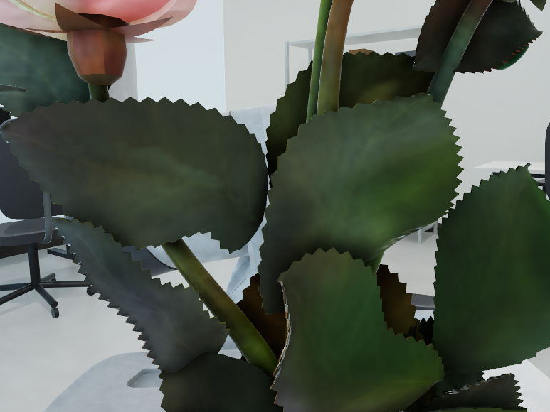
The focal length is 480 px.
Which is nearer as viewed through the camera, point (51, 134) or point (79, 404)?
point (51, 134)

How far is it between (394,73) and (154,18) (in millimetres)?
61

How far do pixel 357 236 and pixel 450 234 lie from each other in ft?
0.075

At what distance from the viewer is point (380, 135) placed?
0.311ft

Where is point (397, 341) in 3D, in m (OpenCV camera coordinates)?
(0.023, 0.025, 0.091)

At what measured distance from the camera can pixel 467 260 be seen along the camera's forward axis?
0.338ft

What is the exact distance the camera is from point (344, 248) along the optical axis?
94 millimetres

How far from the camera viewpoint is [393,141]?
0.094 meters

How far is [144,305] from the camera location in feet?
0.306

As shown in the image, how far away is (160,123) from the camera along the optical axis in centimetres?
9.8

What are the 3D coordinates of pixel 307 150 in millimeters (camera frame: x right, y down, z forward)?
(6, -11, 92)

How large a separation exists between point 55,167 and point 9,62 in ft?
0.127

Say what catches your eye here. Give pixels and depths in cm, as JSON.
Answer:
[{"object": "rose", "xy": [318, 329], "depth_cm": 8.9}]

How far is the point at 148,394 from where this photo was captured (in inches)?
7.45

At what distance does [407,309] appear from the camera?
0.112 metres

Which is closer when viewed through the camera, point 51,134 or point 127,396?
point 51,134

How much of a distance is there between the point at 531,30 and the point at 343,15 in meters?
0.057
